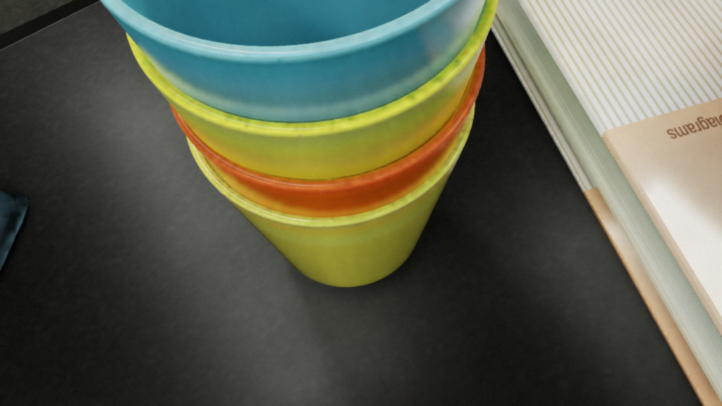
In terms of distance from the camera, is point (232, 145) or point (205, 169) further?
point (205, 169)

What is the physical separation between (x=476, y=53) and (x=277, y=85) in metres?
0.040

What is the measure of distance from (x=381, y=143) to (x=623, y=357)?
14.1 centimetres

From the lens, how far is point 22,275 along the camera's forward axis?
0.738ft

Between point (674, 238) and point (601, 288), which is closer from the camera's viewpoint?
point (674, 238)

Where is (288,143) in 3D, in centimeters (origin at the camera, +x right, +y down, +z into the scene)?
(-1.3, -1.1, 10.4)

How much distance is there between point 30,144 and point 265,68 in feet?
0.697

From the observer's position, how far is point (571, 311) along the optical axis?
208mm

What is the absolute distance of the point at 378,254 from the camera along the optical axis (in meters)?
0.173

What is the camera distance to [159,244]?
22.8 centimetres

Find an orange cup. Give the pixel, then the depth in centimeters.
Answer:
(366, 200), 12.8 centimeters

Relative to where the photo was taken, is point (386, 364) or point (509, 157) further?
point (509, 157)

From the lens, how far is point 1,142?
0.833 feet

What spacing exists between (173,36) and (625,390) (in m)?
0.184

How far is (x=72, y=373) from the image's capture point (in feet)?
0.679

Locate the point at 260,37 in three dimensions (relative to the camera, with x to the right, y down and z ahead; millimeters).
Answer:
(-29, -48, 165)

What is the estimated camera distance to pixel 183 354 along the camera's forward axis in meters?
0.208

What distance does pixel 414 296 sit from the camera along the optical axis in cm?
21.3
